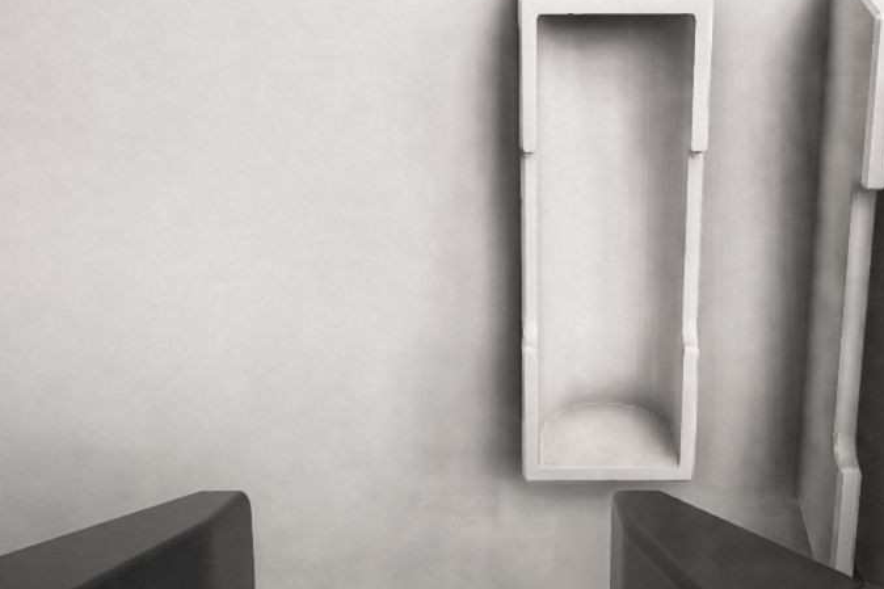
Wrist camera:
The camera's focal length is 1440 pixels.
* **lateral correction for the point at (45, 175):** left
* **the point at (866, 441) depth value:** 14.6 centimetres
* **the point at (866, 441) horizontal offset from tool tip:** right 4.2 centimetres
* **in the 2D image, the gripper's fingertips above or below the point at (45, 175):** below
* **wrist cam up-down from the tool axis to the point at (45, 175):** up 1.7 centimetres
